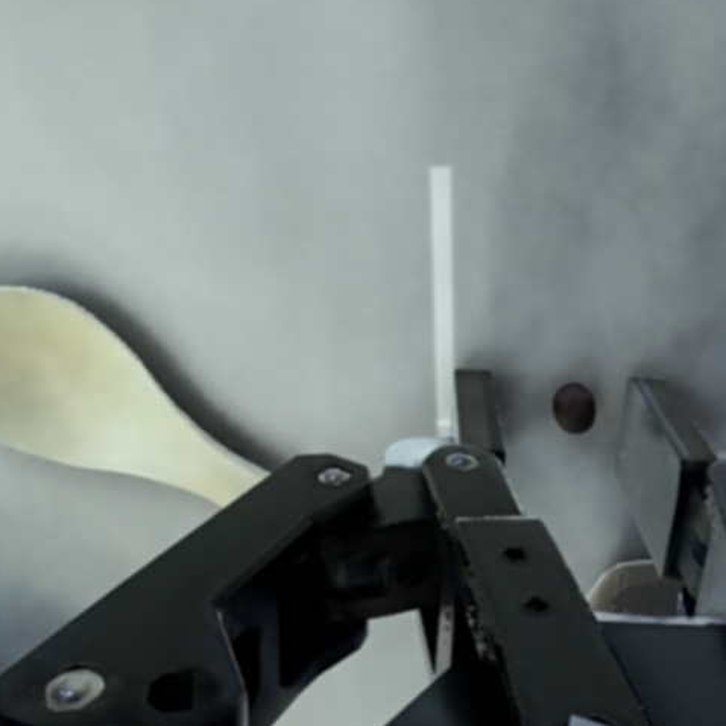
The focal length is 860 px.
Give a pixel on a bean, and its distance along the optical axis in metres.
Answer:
(571, 403), 0.164 metres

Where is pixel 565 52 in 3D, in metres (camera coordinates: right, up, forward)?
(0.033, 0.051, 0.139)

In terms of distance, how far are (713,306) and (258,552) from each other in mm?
101

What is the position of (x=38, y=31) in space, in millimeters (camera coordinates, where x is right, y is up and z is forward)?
(-53, 55, 144)

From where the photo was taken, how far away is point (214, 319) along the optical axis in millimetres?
166

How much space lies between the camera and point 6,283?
0.166m

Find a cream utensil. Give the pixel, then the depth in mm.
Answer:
(101, 407), 173 mm

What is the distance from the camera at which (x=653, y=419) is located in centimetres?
14.6

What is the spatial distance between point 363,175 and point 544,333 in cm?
4.5

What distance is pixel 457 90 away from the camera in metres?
0.143

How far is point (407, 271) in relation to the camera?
15.9 cm

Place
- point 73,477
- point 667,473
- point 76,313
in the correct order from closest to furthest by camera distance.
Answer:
point 667,473
point 76,313
point 73,477

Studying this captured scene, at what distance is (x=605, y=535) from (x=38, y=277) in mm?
127

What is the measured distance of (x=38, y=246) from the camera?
0.162 metres

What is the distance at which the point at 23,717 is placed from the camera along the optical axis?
78mm

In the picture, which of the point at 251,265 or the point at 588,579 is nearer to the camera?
the point at 251,265

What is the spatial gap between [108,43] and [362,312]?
63 mm

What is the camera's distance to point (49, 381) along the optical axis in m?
0.173

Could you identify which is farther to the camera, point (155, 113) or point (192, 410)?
point (192, 410)
